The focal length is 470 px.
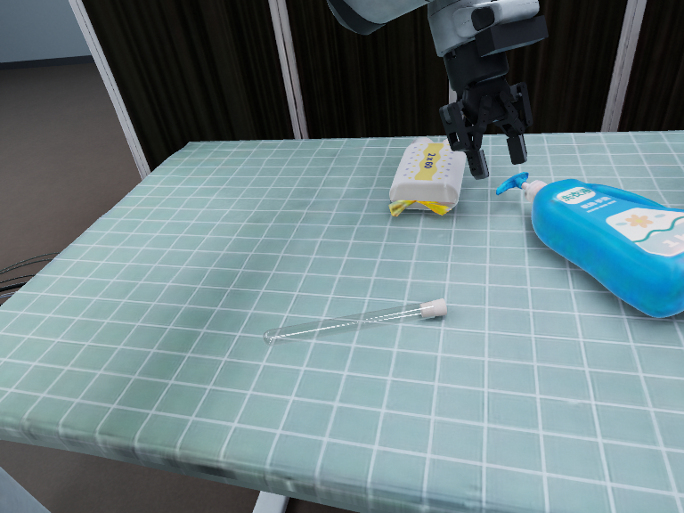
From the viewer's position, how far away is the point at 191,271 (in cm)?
67.9

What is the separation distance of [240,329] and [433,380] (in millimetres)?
237

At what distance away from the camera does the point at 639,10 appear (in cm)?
110.4

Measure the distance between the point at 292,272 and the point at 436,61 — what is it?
639 mm

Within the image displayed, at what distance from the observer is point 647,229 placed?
50.4 centimetres

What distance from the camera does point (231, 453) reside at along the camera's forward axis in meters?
0.443

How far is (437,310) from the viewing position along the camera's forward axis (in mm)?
533

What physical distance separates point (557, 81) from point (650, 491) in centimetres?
99.8

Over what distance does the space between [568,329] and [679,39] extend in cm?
94.2

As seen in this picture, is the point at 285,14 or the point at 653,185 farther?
the point at 285,14

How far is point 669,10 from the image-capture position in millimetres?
1056

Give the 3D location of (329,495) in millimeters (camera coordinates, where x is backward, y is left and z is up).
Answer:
(-416, 11, -210)

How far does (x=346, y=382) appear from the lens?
0.490 meters

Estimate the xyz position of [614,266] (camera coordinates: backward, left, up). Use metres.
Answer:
(-0.500, -0.288, -0.011)

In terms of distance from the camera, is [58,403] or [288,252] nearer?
[58,403]

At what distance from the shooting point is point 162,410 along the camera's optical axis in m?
0.493
